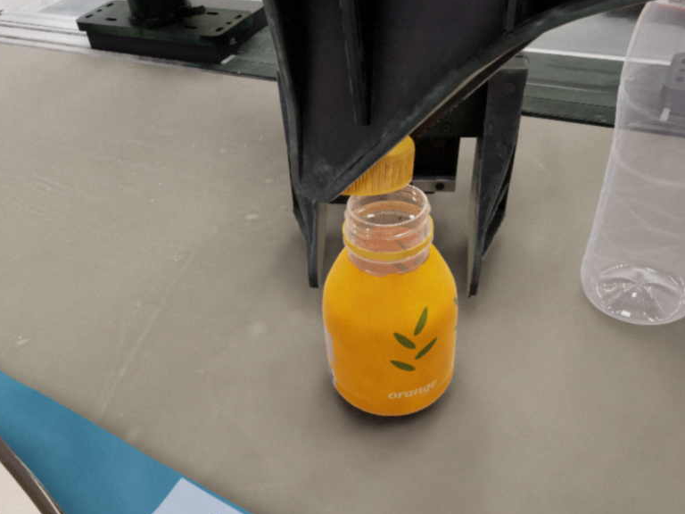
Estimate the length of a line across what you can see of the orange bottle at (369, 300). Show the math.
Physical size ≈ 6.2 cm
Opposite edges: (322, 300), (457, 300)
Size in the image = 457 - 322 = 135 px
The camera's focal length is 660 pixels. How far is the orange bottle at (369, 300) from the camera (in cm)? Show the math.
Depth = focal length × physical size / size in the image = 660 × 6.2 / 135 = 30.3 cm
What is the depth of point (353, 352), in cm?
30.4
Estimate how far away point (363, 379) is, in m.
0.314
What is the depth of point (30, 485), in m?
0.296
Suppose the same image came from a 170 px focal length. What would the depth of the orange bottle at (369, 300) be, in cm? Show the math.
Depth = focal length × physical size / size in the image = 170 × 6.2 / 135 = 7.8 cm
